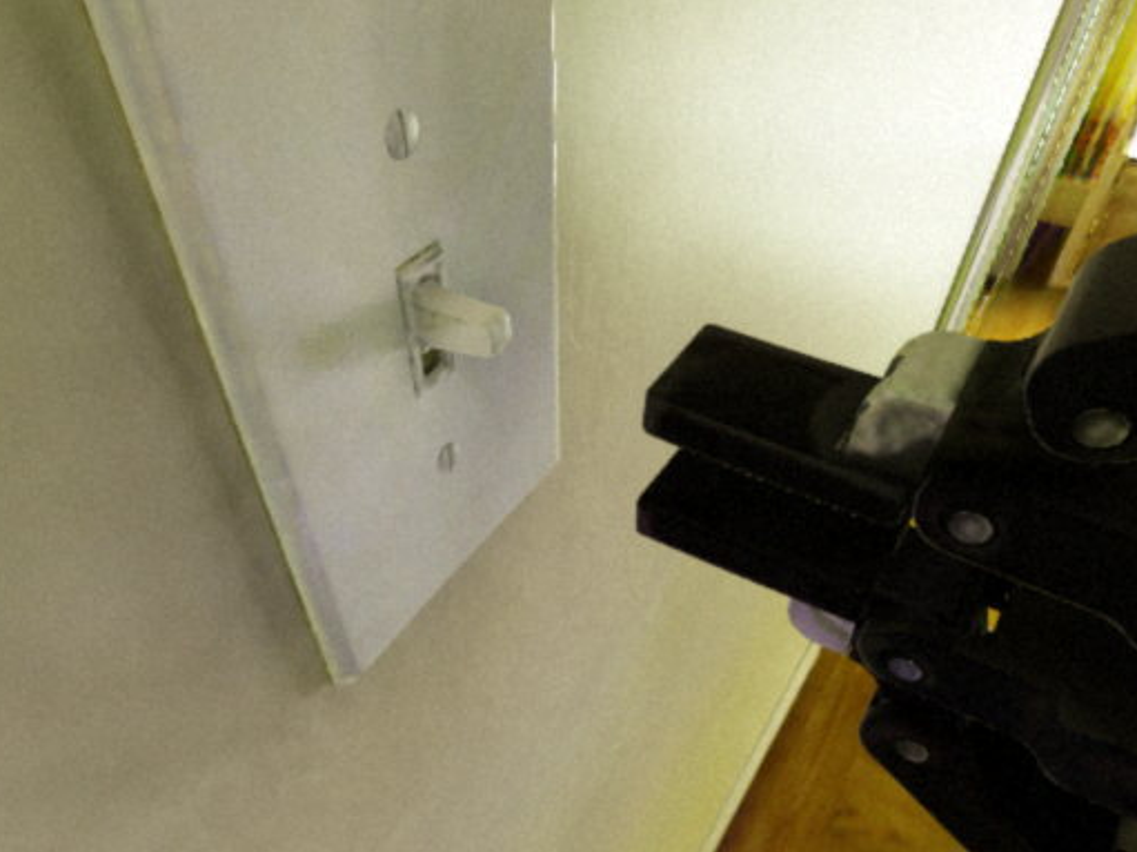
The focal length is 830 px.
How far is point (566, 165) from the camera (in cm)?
16.5
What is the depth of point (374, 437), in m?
0.14
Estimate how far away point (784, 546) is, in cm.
12.4
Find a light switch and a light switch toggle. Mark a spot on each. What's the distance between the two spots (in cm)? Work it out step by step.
Light switch: pixel (243, 14), depth: about 8.9 cm
Light switch toggle: pixel (434, 325), depth: about 13.6 cm
Offset across the image: about 2.6 cm
Depth offset = 13.6 - 8.9 = 4.7 cm
Distance = sqrt(offset across the image^2 + depth offset^2) = sqrt(2.6^2 + 4.7^2) = 5.4 cm
